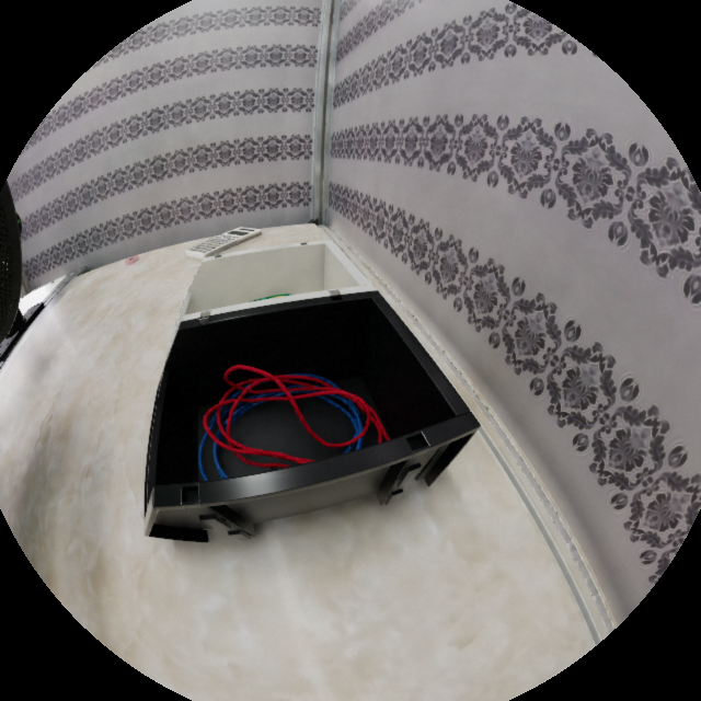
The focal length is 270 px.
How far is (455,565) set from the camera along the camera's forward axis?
0.12 metres

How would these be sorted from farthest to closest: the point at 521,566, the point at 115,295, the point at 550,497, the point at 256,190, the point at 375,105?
the point at 256,190
the point at 115,295
the point at 375,105
the point at 550,497
the point at 521,566

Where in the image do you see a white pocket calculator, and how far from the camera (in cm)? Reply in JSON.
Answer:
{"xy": [203, 248], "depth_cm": 43.6}

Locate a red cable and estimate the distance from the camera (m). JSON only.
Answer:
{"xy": [229, 391], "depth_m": 0.181}

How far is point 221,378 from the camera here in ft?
0.59

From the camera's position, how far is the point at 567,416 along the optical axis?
0.484ft

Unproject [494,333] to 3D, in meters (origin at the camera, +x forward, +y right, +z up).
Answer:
(0.217, 0.131, 0.015)

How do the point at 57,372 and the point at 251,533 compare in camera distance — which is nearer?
the point at 251,533

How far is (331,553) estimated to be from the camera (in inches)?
4.84

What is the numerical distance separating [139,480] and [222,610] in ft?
0.36

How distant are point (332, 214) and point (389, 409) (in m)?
0.58

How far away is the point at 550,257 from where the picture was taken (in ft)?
0.48

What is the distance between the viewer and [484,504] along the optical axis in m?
0.15

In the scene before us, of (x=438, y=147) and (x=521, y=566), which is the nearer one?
(x=521, y=566)

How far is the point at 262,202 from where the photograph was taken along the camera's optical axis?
1.949ft

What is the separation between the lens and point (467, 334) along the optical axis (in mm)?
253

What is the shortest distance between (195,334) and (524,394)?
0.26 meters

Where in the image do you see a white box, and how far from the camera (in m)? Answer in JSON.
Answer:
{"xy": [308, 265], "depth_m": 0.273}

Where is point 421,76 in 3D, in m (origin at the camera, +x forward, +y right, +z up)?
(0.188, 0.085, 0.332)

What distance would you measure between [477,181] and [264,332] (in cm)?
22.5
